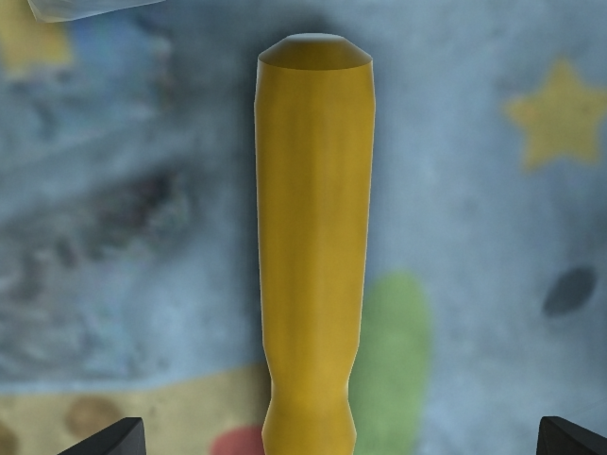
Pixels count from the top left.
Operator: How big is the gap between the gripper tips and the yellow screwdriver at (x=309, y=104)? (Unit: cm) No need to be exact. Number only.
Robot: 5
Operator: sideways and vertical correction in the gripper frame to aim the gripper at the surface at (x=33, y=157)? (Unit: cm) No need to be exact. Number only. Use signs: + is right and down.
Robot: (-6, -3)
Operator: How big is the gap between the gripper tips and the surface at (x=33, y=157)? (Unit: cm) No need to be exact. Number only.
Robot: 8
